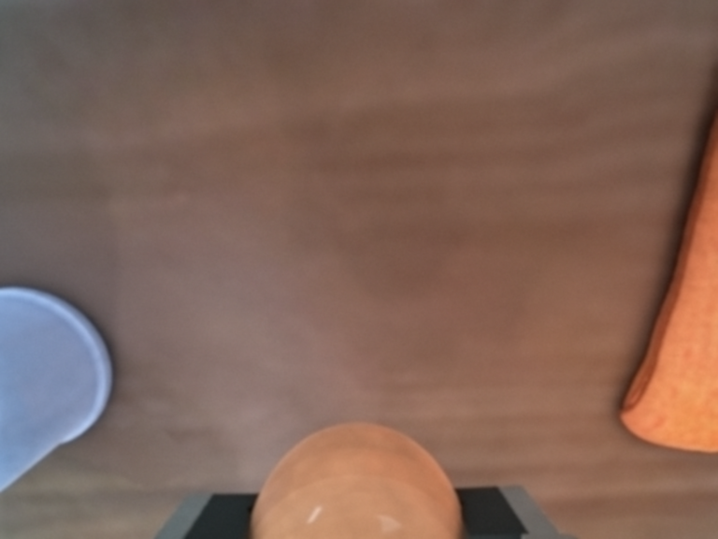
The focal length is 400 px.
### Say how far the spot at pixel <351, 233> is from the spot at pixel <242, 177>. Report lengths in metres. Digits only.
0.035

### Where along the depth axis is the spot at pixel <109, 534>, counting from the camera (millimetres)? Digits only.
138

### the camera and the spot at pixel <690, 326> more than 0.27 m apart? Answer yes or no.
no

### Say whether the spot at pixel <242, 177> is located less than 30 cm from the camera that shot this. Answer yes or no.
yes

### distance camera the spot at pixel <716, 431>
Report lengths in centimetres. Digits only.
11.9

